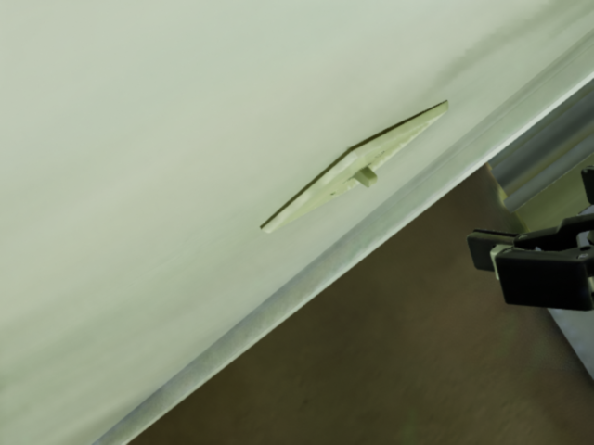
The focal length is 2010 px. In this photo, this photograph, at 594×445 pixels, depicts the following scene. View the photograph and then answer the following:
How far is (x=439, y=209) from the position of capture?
106.09 inches

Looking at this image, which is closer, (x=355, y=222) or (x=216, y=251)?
(x=216, y=251)

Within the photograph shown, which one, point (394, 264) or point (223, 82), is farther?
point (394, 264)

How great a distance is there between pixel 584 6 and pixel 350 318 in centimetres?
146.3

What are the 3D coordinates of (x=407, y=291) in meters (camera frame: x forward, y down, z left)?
(2.624, 0.090, -0.144)

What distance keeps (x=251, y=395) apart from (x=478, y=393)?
322 mm

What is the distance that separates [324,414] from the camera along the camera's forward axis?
98.57 inches

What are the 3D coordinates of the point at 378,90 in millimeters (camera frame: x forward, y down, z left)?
(1011, -66, -41)

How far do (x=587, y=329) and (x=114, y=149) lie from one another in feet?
6.260

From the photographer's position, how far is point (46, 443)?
5.731ft

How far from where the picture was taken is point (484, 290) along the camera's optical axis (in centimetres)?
267.5

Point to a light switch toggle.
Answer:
[366,176]

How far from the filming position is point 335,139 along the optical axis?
1080mm

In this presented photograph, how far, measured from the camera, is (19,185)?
0.765 metres

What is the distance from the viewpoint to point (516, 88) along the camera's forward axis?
4.245 ft

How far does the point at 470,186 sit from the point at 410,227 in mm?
120

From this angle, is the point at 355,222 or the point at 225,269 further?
the point at 355,222

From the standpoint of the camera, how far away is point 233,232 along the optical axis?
119.0 cm
